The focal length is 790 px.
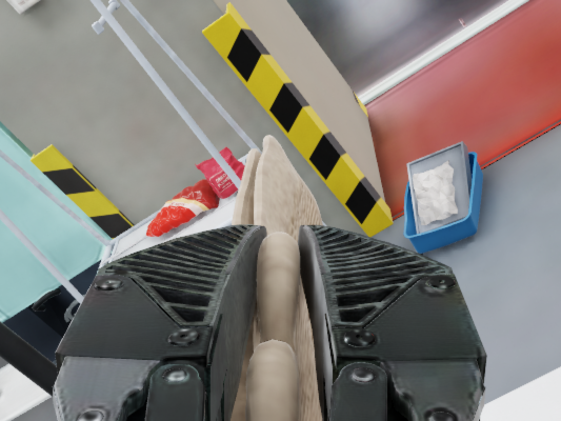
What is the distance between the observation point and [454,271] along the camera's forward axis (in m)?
2.02

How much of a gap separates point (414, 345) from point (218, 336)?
0.109 ft

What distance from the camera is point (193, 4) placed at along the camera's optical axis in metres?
1.98

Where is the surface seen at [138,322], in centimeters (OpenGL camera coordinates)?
(-2.4, -1.9, -13.5)

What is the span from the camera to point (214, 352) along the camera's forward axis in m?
0.13

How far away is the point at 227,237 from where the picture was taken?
181 mm

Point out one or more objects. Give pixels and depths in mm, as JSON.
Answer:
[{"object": "paper", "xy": [433, 203], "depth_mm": 2136}, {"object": "blue bin", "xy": [445, 239], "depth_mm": 2078}, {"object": "snack bag", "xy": [181, 215], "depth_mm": 2032}]

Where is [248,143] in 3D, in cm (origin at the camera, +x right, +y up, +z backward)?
(-8.4, 17.8, -210.0)

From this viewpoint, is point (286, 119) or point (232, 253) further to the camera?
point (286, 119)

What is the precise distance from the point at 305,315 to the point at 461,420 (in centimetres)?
10.4

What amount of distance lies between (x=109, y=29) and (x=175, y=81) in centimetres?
21.0

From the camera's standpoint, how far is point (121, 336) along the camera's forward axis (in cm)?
13.1

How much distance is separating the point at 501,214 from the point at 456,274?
211 millimetres

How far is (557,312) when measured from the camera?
67.07 inches

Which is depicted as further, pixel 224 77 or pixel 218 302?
pixel 224 77

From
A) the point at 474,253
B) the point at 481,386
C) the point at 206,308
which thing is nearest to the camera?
the point at 481,386

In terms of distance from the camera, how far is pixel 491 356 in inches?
68.20

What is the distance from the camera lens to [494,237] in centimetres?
201.2
